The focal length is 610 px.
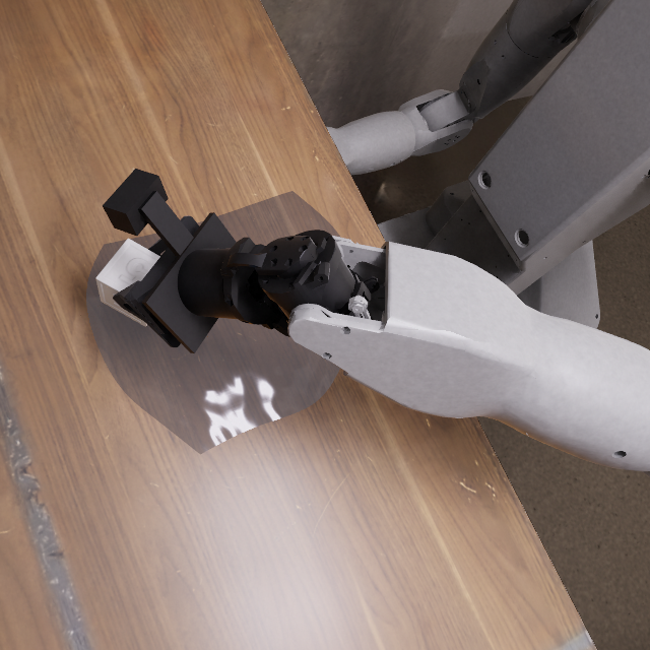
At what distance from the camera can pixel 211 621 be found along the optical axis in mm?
568

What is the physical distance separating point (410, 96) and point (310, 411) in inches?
60.69

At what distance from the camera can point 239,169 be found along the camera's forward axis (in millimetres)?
766

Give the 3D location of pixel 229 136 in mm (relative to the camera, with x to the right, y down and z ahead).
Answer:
(-122, -239, 780)

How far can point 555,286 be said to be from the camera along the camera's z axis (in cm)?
140.3

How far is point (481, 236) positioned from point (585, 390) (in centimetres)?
78.2

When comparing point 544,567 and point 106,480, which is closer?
point 106,480

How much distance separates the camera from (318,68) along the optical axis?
5.342 feet

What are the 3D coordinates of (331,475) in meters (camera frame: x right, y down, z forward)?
(0.007, 0.159, 0.650)

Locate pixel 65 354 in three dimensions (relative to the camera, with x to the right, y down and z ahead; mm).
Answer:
(-263, 30, 623)

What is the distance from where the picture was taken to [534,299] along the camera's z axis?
1401 millimetres

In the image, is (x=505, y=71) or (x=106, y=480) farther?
(x=505, y=71)

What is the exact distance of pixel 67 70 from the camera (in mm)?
752

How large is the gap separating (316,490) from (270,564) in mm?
86

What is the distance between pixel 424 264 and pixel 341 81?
1422mm

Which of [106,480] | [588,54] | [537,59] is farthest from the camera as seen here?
[537,59]

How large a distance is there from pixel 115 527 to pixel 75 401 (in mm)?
129

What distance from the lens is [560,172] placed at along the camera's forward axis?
2.985 feet

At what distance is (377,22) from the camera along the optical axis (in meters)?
1.567

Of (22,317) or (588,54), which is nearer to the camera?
(22,317)

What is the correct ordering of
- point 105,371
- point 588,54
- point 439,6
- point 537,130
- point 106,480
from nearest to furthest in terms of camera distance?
point 106,480, point 105,371, point 588,54, point 537,130, point 439,6

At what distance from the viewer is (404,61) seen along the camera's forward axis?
1764mm

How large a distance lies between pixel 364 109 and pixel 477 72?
79.1 cm
